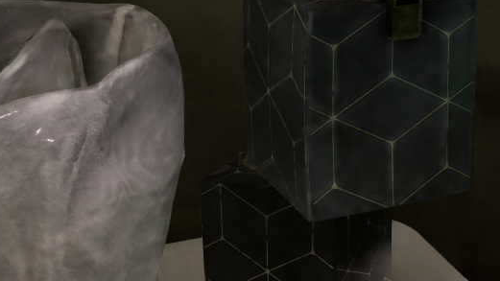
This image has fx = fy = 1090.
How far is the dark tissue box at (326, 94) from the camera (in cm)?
71.7
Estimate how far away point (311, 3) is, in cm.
63.6
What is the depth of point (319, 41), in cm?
62.8
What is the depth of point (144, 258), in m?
0.588
